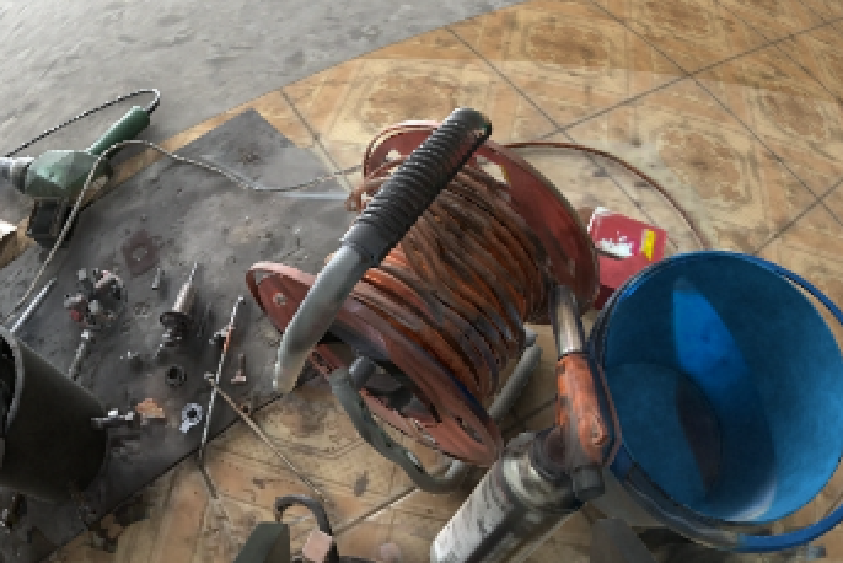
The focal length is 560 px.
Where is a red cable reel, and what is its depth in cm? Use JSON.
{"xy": [419, 237], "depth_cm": 37.1}
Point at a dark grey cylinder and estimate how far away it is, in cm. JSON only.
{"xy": [43, 465], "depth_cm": 40.9}
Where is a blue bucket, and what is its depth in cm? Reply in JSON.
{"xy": [738, 357], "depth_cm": 47.9}
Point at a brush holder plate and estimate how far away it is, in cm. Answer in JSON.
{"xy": [89, 318], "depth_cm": 55.1}
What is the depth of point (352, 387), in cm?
38.8
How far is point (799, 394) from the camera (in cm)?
40.8
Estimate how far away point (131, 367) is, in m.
0.553
